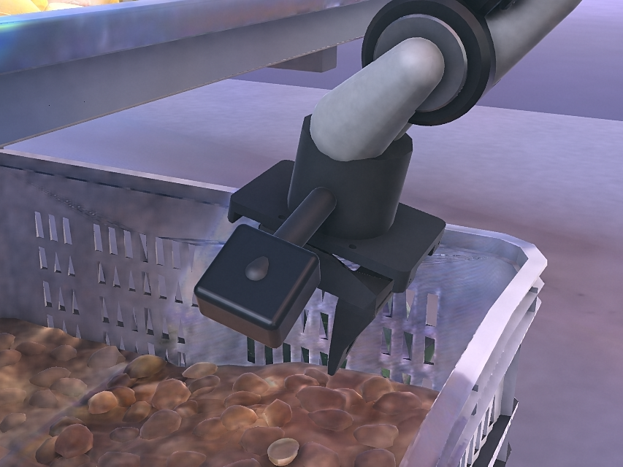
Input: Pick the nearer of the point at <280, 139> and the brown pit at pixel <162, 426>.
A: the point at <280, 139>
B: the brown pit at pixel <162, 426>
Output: B
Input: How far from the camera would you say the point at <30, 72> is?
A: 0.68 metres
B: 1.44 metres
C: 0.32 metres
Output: C
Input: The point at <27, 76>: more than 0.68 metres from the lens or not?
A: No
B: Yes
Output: A
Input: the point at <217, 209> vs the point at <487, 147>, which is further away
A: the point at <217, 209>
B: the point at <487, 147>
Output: B
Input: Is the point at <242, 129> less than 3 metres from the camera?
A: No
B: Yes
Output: B
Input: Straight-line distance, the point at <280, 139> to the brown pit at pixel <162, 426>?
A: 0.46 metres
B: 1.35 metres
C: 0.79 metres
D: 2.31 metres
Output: B
